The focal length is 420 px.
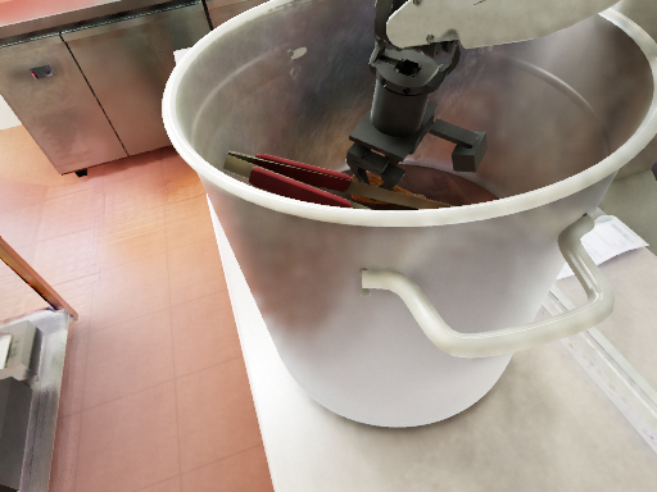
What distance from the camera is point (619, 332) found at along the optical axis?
21.47 inches

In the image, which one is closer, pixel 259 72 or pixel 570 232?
pixel 570 232

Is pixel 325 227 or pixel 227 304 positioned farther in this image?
pixel 227 304

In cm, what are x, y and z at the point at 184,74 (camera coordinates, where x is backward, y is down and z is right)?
(-35.7, -14.4, -12.2)

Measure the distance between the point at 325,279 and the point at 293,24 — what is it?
1.041 feet

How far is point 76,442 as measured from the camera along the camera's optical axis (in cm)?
128.2

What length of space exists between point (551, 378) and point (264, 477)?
0.920 metres

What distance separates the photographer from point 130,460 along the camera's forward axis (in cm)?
123.2

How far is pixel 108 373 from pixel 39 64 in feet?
4.211

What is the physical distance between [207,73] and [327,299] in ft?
0.809

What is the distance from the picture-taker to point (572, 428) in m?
0.476

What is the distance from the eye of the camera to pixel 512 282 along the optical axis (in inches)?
11.41

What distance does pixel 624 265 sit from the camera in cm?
61.1

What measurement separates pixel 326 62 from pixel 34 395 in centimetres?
138.6

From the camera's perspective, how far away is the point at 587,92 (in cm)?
37.9

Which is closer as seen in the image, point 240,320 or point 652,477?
point 652,477

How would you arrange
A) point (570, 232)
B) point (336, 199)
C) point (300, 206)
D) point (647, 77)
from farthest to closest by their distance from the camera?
point (336, 199) → point (647, 77) → point (570, 232) → point (300, 206)

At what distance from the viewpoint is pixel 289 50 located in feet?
1.554

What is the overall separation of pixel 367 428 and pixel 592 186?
371mm

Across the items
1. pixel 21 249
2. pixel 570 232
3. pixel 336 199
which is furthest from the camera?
pixel 21 249

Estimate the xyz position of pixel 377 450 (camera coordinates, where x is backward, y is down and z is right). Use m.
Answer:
(-0.482, 0.233, 0.056)

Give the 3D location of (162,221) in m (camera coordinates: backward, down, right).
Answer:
(-1.902, -0.112, -0.745)

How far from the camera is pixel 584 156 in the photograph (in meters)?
0.386
